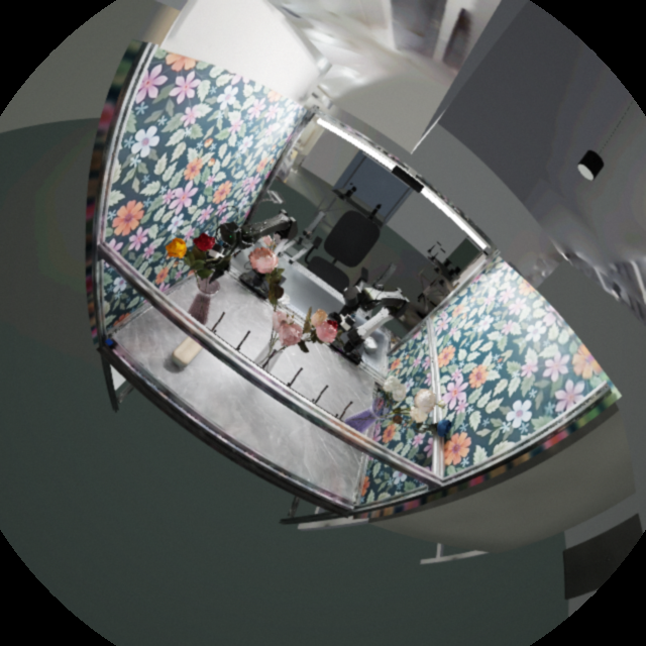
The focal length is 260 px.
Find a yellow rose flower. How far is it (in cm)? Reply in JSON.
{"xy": [181, 249], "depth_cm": 65.9}
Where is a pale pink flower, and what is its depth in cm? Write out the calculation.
Location: (287, 329)
Endpoints: (286, 345), (288, 313)
Span in the image = sqrt((288 - 286)^2 + (345 - 313)^2) = 32 px
Real span: about 9.6 cm
Distance = focal length * real span / span in the image = 260 * 9.6 / 32 = 78.0 cm
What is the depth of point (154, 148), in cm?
50.1
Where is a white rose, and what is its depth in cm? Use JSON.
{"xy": [423, 399], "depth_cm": 83.1}
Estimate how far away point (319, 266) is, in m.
2.655
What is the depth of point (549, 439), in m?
0.433
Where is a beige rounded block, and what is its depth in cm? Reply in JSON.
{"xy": [191, 351], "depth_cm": 89.0}
